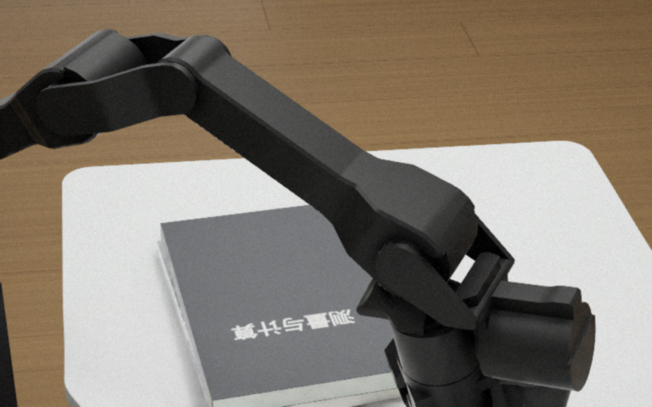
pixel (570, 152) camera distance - 143.9 centimetres
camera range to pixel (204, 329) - 110.9 centimetres
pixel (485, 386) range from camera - 86.4 centimetres
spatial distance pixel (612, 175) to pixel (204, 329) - 175.2 centimetres
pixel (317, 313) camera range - 113.3 centimetres
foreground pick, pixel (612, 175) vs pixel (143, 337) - pixel (143, 337)
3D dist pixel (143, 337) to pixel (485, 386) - 39.5 centimetres
